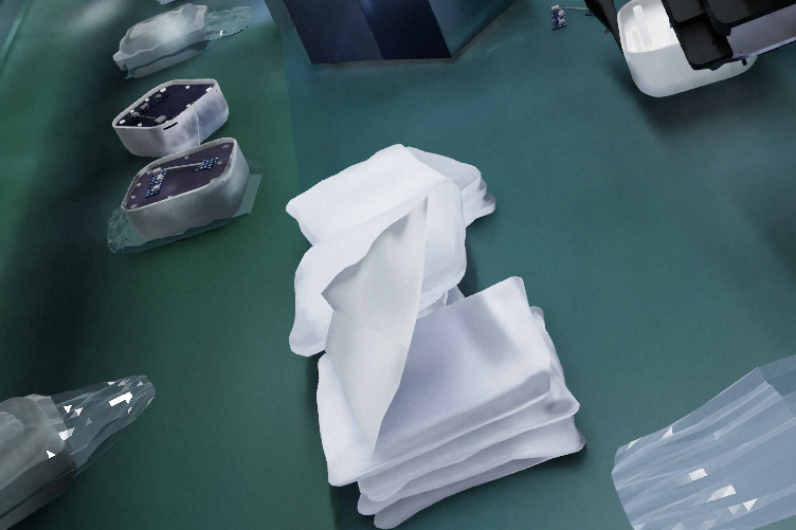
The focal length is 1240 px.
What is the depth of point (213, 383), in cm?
84.9
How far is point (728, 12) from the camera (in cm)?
56.0
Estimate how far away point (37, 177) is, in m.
1.32
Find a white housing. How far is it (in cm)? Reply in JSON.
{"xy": [204, 115], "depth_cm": 121.0}
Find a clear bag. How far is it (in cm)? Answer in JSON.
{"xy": [718, 458], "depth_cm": 58.4}
